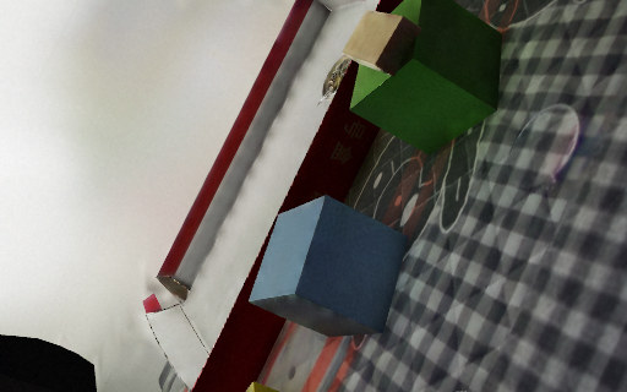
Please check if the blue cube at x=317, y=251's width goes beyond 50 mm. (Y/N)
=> Y
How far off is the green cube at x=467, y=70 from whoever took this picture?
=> Close to 408 mm.
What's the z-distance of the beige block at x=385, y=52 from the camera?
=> Looks like 393 mm.
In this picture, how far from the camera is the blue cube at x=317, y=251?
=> Looks like 400 mm.
